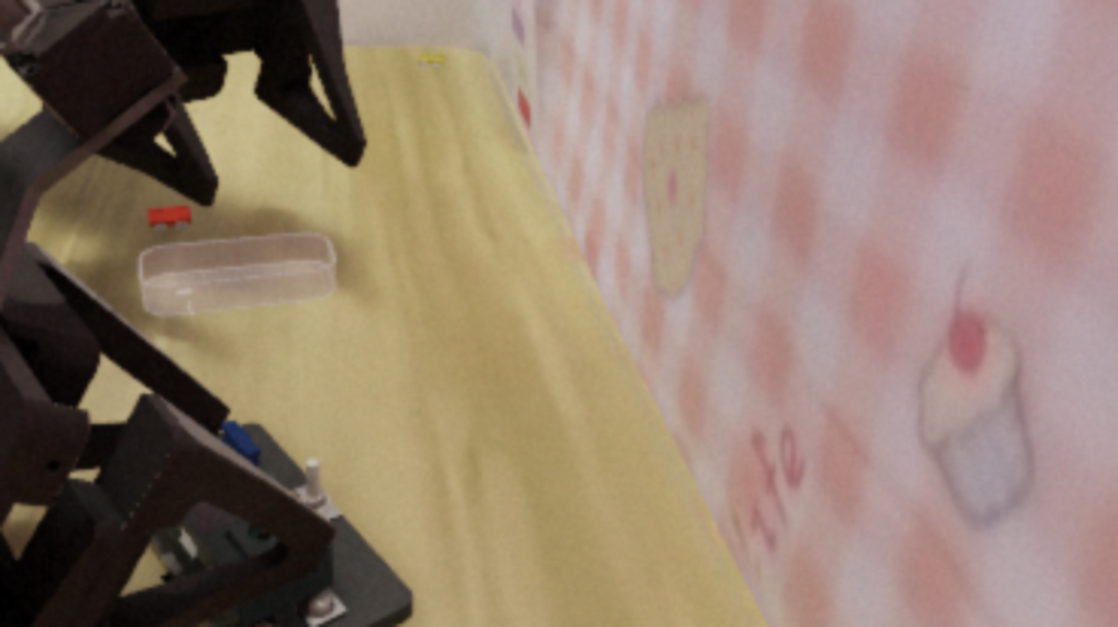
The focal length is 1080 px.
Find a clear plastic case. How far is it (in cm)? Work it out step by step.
Location: (240, 283)
Endpoints: (140, 282), (336, 264)
Size in pixels = √((336 - 140)² + (282 - 264)²) = 197 px
Actual size ≈ 8.2 cm
Depth = focal length × actual size / size in pixels = 1080 × 8.2 / 197 = 45.0 cm
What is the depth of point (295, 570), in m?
0.278
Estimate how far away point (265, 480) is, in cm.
25.4
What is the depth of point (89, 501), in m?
0.221
